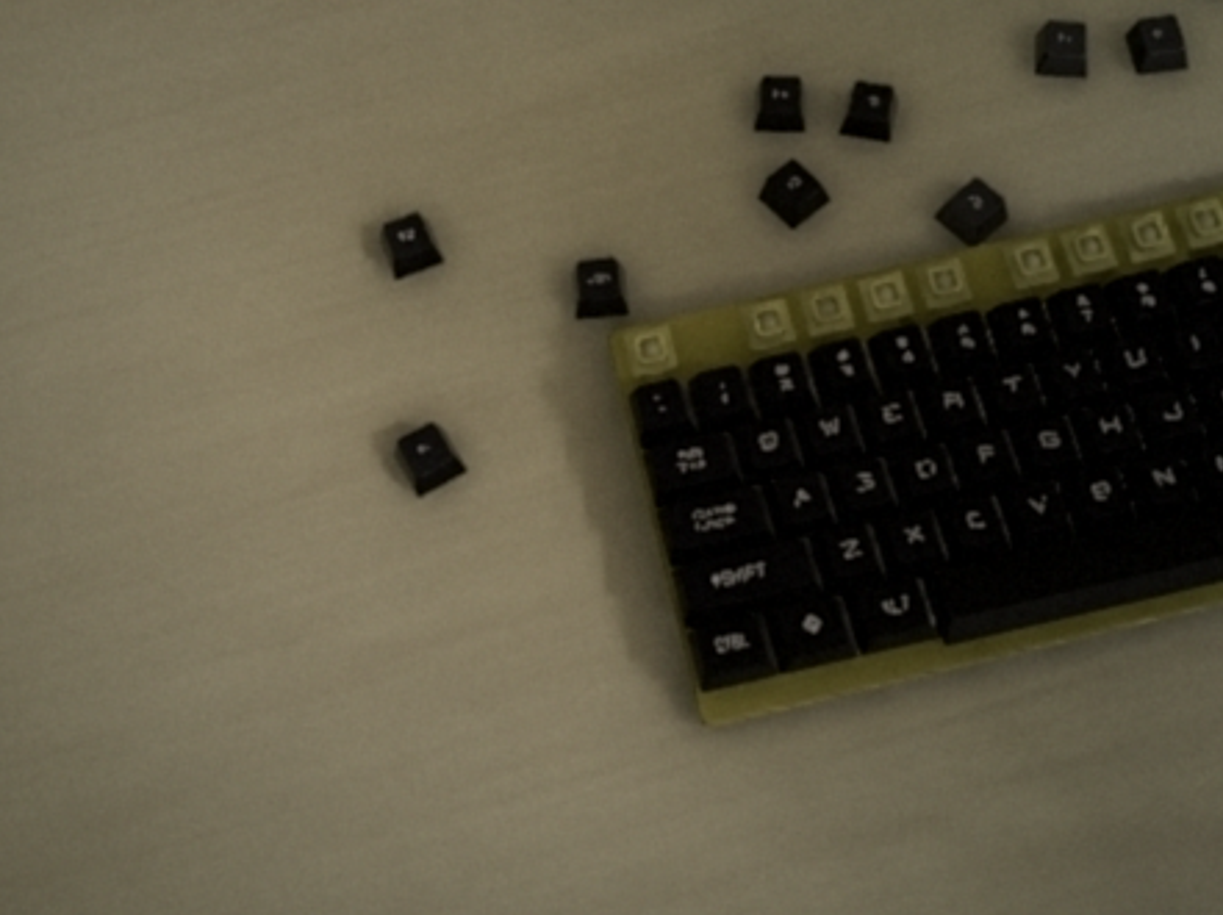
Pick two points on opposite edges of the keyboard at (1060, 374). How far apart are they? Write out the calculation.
Real size: about 12.4 cm
Edge pixels: (1028, 235), (1120, 629)
Size in pixels = sqrt((1120 - 1028)^2 + (629 - 235)^2) = 405 px
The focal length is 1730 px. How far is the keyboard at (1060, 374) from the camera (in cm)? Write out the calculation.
Depth = focal length * real size / size in pixels = 1730 * 12.4 / 405 = 53.0 cm
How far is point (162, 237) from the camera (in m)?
0.595
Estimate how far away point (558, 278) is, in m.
0.575
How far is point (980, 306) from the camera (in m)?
0.539
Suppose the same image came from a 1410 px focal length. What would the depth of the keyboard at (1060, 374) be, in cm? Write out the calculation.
Depth = focal length * real size / size in pixels = 1410 * 12.4 / 405 = 43.2 cm
